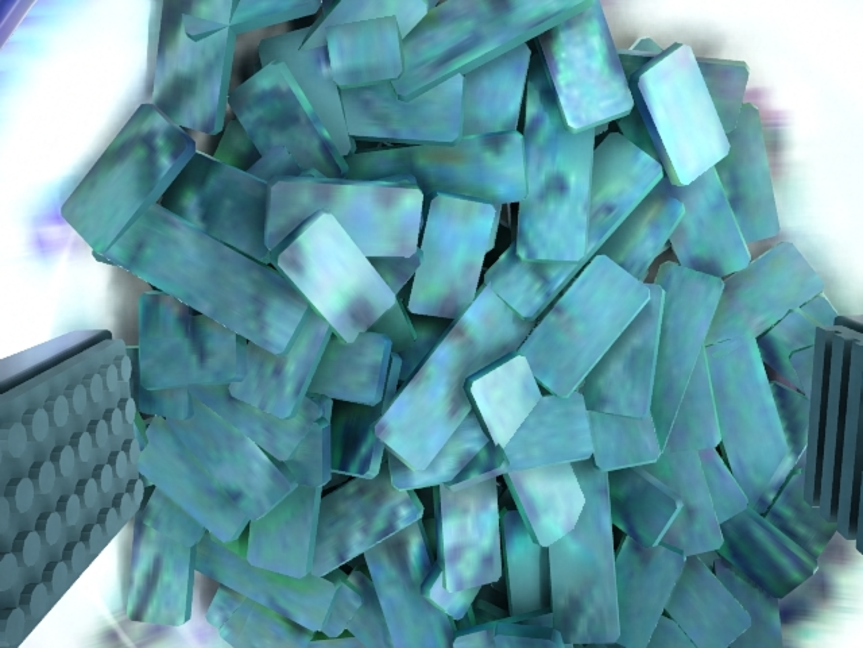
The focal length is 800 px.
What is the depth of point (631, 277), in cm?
13.6
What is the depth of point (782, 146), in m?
0.144
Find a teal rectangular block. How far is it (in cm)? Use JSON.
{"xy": [297, 126], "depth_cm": 12.9}
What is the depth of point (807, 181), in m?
0.146
